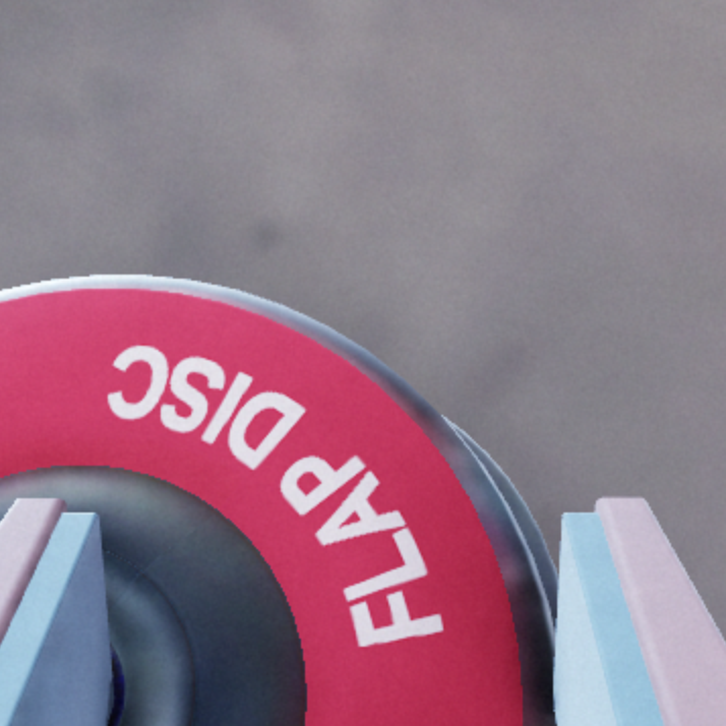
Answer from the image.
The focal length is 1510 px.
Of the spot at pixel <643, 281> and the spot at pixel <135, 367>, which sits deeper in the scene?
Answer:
spot at pixel <643, 281>
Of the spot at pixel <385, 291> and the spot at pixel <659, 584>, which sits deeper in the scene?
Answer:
spot at pixel <385, 291>
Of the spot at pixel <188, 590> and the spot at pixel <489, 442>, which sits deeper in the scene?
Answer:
spot at pixel <489, 442>
